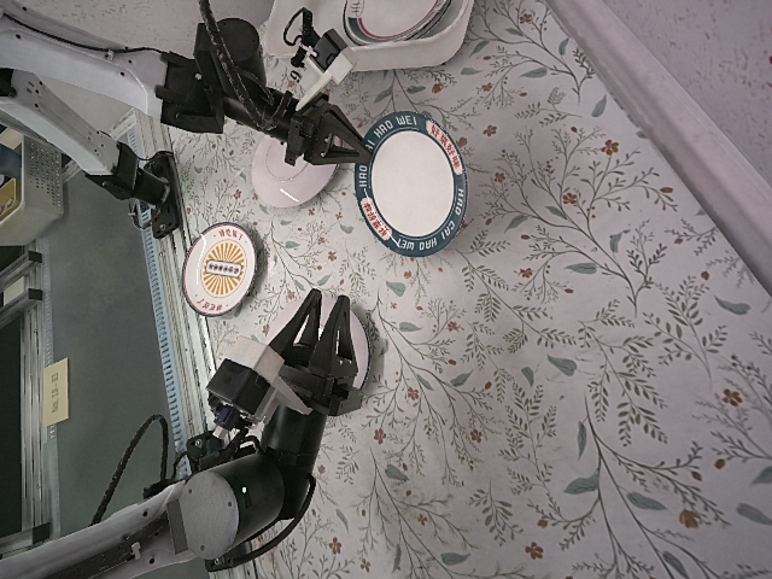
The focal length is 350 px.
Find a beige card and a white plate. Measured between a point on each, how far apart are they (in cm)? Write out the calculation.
Beige card: at (52, 385), depth: about 81.8 cm
White plate: at (409, 217), depth: about 47.1 cm
Offset in the image plane: about 82.5 cm
Depth offset = 81.8 - 47.1 = 34.7 cm
Total distance = sqrt(offset in the image plane^2 + depth offset^2) = sqrt(82.5^2 + 34.7^2) = 89.5 cm
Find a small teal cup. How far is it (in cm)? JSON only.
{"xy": [4, 158], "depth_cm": 86.9}
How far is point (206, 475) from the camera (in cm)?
26.1
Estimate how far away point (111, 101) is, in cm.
87.6
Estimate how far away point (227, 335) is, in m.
0.63
